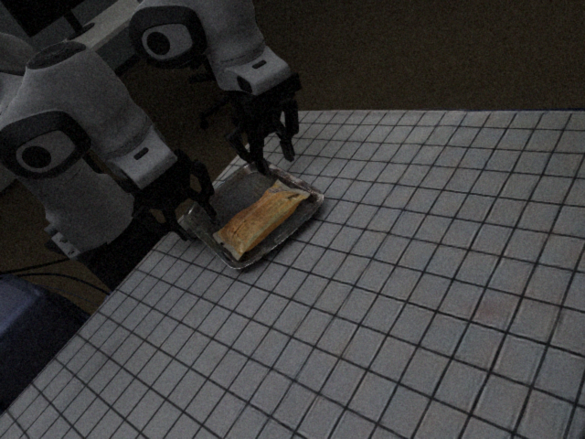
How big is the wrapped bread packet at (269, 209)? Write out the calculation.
Actual size ~ 14.9 cm
Edge pixels: (225, 247), (295, 188)
Apparent size = sqrt((295 - 225)**2 + (247 - 188)**2) = 92 px
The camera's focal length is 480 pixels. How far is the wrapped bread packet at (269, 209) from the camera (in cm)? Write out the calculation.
Distance from the camera = focal length * actual size / apparent size = 480 * 14.9 / 92 = 77.7 cm
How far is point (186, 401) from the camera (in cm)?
60.5
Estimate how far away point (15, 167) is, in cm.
60.1
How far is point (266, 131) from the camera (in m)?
0.80
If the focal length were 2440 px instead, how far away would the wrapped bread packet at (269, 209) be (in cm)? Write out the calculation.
Distance from the camera = focal length * actual size / apparent size = 2440 * 14.9 / 92 = 395.2 cm
